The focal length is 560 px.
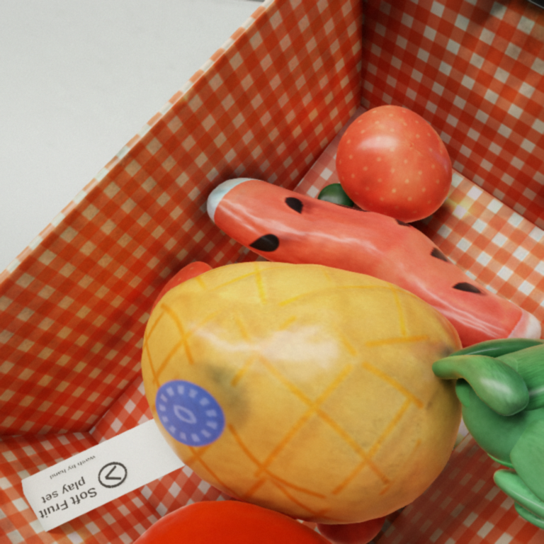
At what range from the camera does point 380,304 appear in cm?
15.0

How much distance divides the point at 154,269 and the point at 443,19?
0.149m

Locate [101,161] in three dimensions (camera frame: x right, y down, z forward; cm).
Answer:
(-9.5, -6.2, 31.2)

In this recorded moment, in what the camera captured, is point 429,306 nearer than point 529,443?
No

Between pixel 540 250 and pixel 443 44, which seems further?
pixel 540 250

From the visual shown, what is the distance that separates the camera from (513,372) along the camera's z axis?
0.123 metres

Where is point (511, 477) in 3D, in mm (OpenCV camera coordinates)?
(57, 49, 133)

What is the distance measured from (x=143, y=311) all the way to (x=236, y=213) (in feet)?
0.217

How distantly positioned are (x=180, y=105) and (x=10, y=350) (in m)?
0.108

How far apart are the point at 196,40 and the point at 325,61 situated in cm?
12.2

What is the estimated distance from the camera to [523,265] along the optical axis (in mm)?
238

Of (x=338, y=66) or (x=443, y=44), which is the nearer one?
(x=443, y=44)

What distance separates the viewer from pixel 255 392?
0.141 meters

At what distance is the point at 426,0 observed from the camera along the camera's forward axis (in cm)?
20.7

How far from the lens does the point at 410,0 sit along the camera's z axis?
21.2 centimetres

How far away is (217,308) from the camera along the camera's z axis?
0.505 ft

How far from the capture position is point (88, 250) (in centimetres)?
20.3
